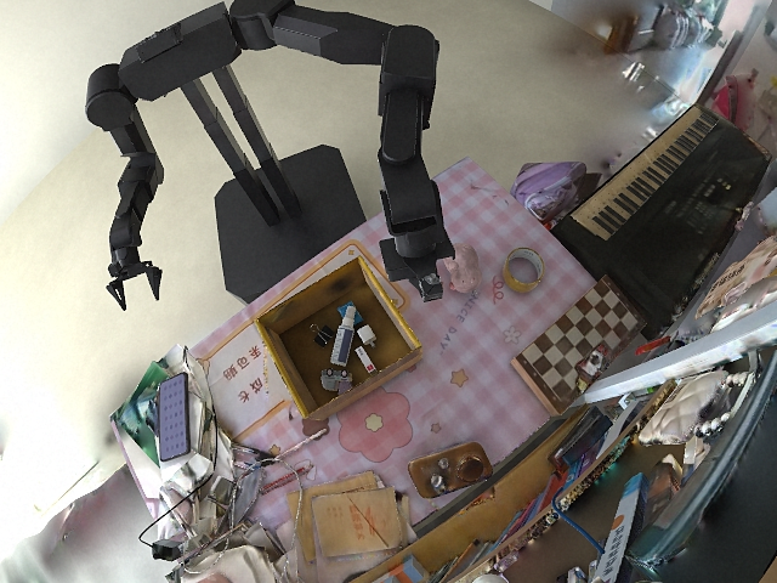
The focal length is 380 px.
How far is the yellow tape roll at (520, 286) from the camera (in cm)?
80.2
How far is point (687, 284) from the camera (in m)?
0.654
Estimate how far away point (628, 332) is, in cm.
66.5
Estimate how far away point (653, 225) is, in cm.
74.0
